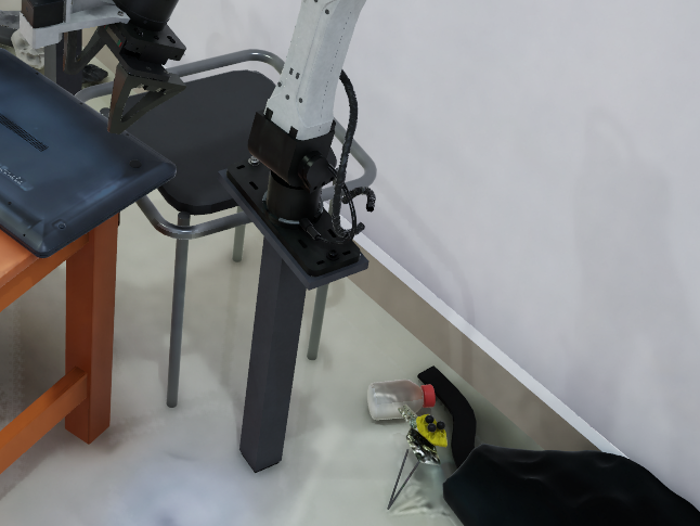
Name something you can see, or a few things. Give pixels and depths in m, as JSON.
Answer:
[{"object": "bottle", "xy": [415, 395], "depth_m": 2.162}]

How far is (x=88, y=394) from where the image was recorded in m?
2.02

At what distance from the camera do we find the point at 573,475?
79.78 inches

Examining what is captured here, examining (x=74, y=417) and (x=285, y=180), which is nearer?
(x=285, y=180)

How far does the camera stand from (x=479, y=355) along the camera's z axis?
220.8cm

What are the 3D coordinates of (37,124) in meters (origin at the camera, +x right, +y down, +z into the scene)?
(-0.376, -0.167, 1.838)

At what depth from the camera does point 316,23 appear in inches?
62.67

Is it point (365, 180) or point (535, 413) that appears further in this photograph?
point (535, 413)

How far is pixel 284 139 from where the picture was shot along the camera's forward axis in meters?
1.67

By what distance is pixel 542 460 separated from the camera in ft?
6.75

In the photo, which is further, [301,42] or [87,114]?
[87,114]

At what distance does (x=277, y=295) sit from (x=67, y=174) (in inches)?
11.39

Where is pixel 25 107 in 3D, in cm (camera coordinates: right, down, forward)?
(-39.5, -18.9, 185.7)

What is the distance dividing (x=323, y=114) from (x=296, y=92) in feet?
0.14

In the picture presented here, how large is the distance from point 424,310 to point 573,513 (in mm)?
426

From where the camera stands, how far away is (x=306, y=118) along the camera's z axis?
5.405 feet

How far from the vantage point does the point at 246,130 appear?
202.3 centimetres

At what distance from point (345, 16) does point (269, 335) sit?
1.562 feet
